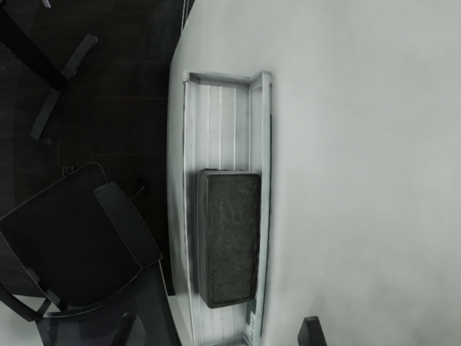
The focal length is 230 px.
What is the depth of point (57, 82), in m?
0.847
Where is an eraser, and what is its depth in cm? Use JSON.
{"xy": [228, 188], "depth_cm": 18.5}
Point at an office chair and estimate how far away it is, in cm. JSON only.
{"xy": [101, 236], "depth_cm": 72.3}
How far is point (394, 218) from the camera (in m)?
0.089
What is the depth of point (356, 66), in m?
0.105
